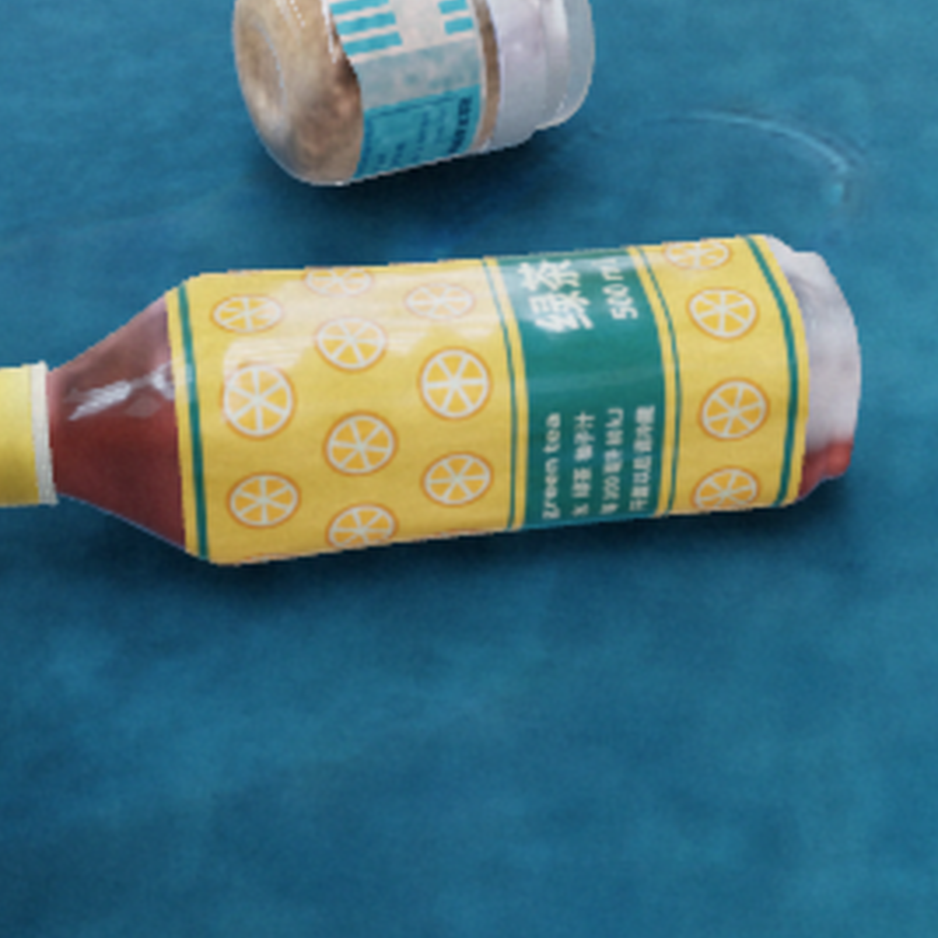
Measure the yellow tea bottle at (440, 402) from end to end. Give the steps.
Real size: about 18.5 cm
Opposite edges: (32, 432), (860, 373)
Size in pixels = sqrt((860 - 32)^2 + (432 - 373)^2) = 830 px
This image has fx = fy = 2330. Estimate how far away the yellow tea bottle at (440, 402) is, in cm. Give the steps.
Distance = focal length * real size / size in pixels = 2330 * 18.5 / 830 = 51.9 cm
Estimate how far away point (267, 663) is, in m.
0.51
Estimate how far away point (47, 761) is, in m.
0.48
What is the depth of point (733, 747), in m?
0.49
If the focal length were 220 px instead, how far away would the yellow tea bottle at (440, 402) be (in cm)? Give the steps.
Distance = focal length * real size / size in pixels = 220 * 18.5 / 830 = 4.9 cm
